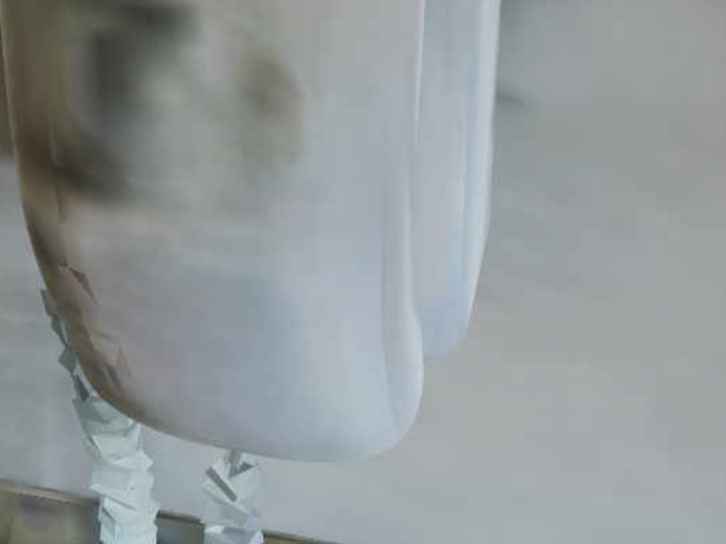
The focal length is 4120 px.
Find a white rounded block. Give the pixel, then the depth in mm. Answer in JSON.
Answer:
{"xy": [165, 158], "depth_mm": 562}

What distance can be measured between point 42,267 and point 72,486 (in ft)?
0.870

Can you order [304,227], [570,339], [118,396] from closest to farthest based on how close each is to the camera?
[304,227] < [118,396] < [570,339]

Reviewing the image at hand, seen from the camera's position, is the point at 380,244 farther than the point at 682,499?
No

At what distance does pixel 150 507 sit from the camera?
0.788 m

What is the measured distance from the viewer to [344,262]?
0.580 meters

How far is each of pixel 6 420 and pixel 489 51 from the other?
0.249m

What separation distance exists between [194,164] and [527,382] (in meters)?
0.220

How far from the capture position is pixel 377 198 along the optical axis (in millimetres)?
567

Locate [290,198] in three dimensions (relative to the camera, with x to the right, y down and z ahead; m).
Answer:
(-0.010, -0.010, 0.562)

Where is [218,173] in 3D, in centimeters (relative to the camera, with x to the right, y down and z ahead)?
(-2.0, -1.3, 56.2)

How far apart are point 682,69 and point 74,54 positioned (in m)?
0.136

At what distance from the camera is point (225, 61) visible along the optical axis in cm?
54.2

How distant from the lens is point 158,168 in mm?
563

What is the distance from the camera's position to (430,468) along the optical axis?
2.699 feet

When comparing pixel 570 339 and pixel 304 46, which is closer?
pixel 304 46

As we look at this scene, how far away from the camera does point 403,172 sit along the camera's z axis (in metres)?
0.569

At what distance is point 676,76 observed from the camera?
648 millimetres
